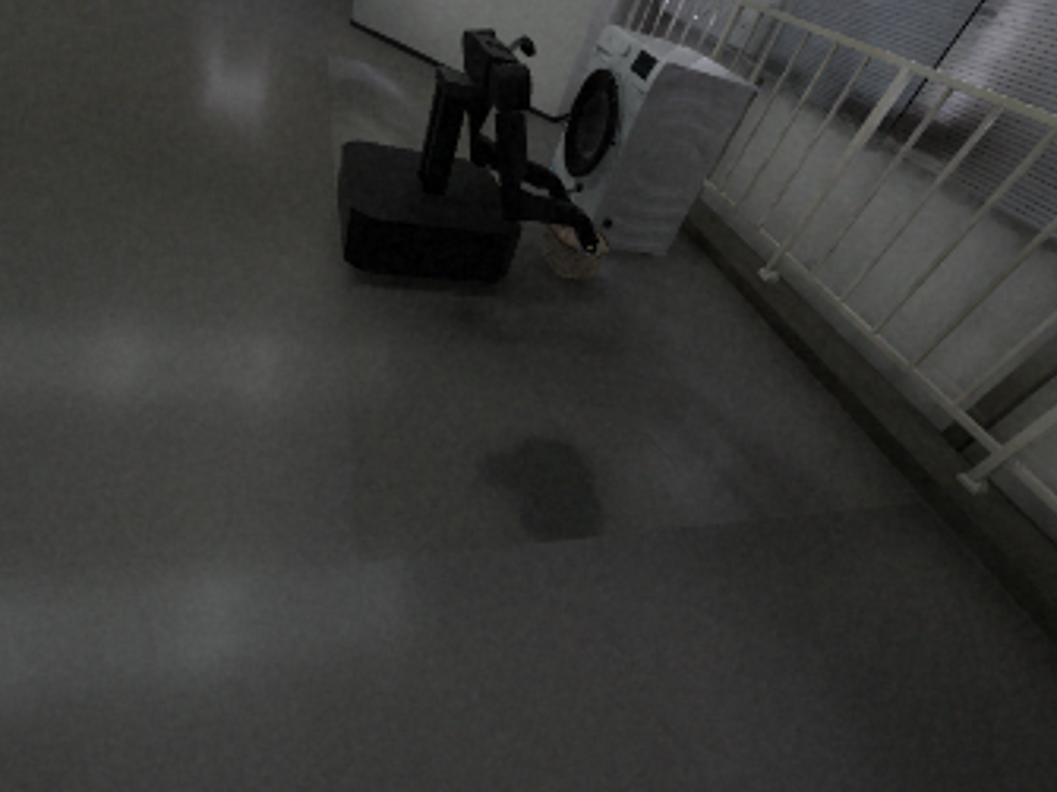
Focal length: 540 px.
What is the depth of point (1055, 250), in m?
1.892
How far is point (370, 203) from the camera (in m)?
1.782
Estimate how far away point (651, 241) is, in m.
2.651
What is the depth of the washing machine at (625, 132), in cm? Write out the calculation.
Actual size ≈ 72.6 cm
Opposite edges: (574, 102), (706, 179)
Apparent size = √((706 − 574)² + (179 − 102)²) = 153 px
Depth = focal length × actual size ÷ apparent size = 540 × 72.6 ÷ 153 = 256.2 cm
